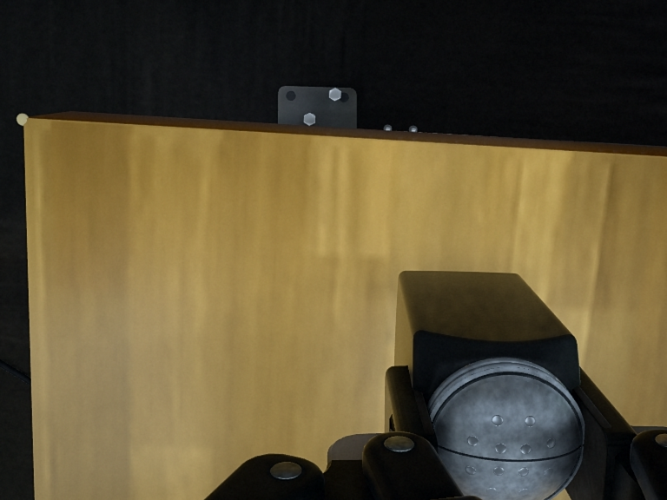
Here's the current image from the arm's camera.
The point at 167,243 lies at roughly 233 mm from the camera.
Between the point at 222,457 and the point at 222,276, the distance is 62 mm.
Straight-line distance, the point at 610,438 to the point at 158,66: 873 mm.
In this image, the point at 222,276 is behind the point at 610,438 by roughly 105 mm.
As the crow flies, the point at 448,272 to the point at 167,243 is 89 mm.
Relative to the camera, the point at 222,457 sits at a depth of 249 mm.
